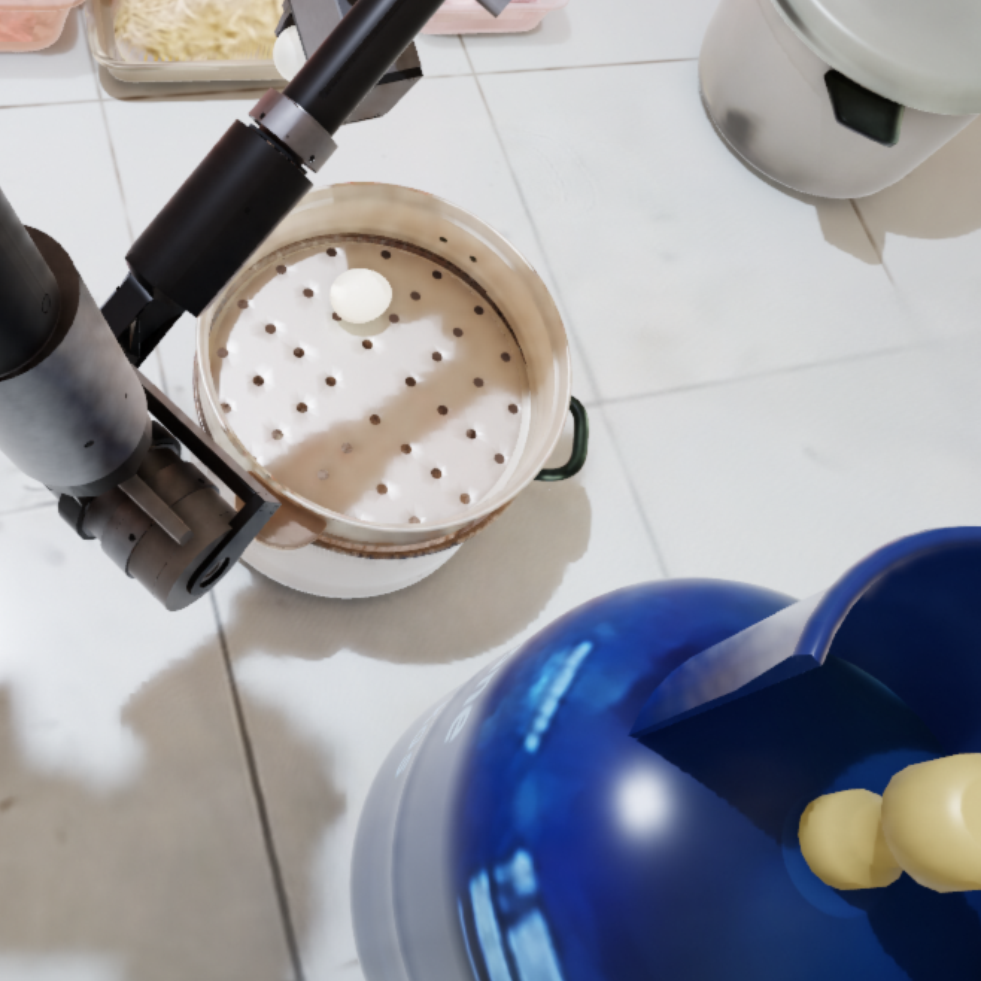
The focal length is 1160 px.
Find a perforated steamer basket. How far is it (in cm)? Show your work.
Location: (403, 345)
Endpoints: (198, 377), (569, 349)
Span in the image = sqrt((569 - 198)^2 + (377 - 349)^2) = 372 px
Physical span ≈ 28.4 cm
Distance = focal length * physical span / span in the image = 1160 * 28.4 / 372 = 88.6 cm
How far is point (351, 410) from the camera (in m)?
0.893
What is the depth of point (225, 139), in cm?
59.8
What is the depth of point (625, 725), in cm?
54.0
